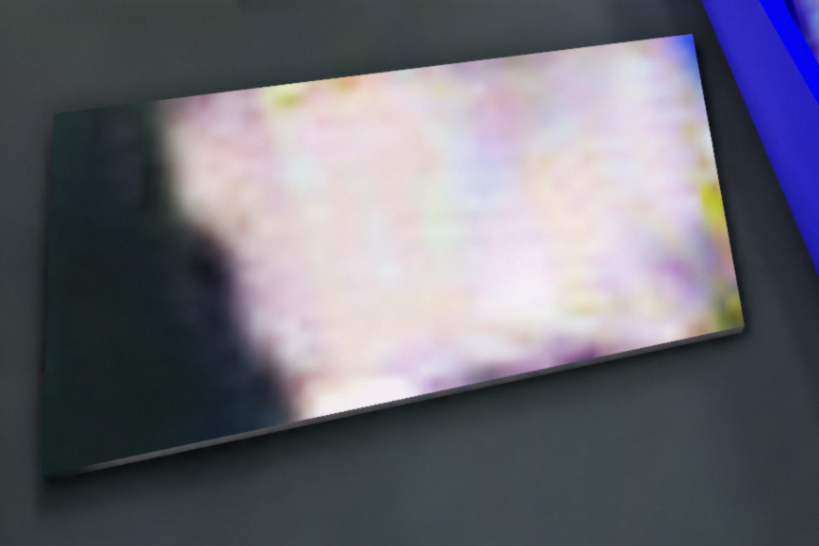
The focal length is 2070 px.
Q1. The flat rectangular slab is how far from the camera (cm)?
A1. 35.6 cm

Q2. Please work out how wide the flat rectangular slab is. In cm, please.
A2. 6.0 cm

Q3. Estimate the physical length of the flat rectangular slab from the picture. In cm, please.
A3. 11.7 cm

